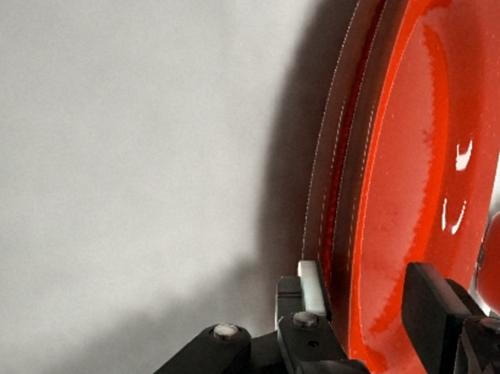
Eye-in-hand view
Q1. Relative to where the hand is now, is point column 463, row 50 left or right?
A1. Right.

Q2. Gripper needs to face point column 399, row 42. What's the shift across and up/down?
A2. Right by 1.1 cm, up by 7.3 cm.

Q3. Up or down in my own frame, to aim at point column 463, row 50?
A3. Up.

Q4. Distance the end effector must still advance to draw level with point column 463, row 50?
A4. 16.5 cm.

